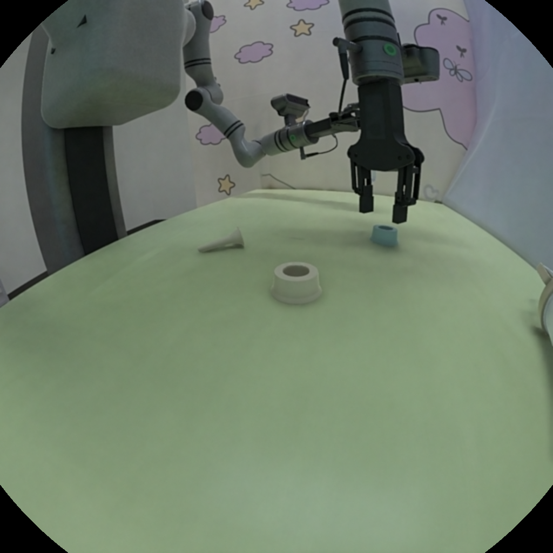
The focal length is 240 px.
| 3D dist the teal coupler ring seen at [380, 235] to the beige coupler ring seen at [297, 290] | 15.1 centimeters |
| 3D dist the surface at [280, 469] to the surface at [399, 79] | 29.6 centimeters |
| 3D dist the surface at [294, 189] to the surface at [292, 405] | 70.8 centimeters |
| 3D dist the surface at [291, 193] to the surface at [138, 452] | 64.6 centimeters |
| depth to the teal coupler ring seen at [380, 235] | 24.4 centimeters |
| range to the beige coupler ring seen at [297, 290] | 14.7 centimeters |
| foreground pick, the surface at [280, 469] vs the surface at [291, 193] | The surface at [280, 469] |
